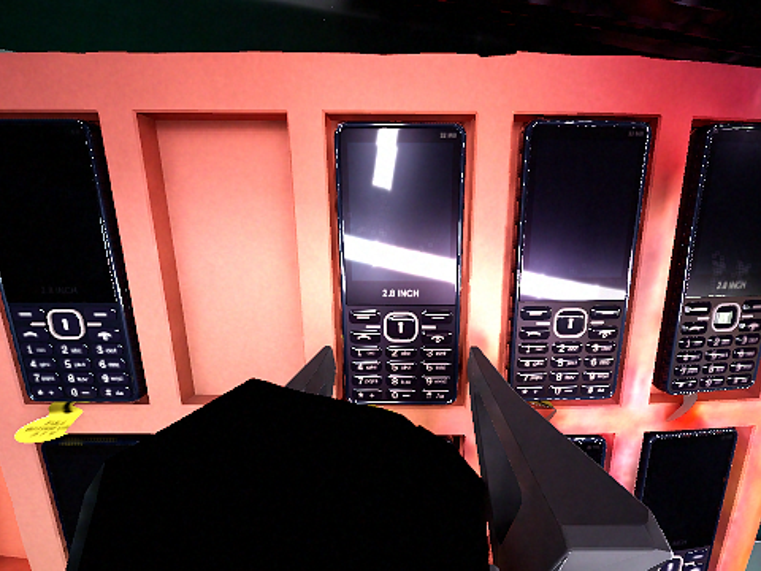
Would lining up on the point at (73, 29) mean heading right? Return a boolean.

false

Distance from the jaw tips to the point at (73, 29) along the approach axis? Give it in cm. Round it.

22 centimetres

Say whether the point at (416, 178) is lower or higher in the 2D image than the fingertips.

higher

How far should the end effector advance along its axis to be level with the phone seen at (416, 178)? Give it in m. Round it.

0.04 metres

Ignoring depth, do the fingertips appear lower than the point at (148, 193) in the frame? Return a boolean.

true

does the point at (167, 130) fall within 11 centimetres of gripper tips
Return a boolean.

false

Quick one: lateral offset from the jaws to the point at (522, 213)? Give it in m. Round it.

0.05 metres to the right

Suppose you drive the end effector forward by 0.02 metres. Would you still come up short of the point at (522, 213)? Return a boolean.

true

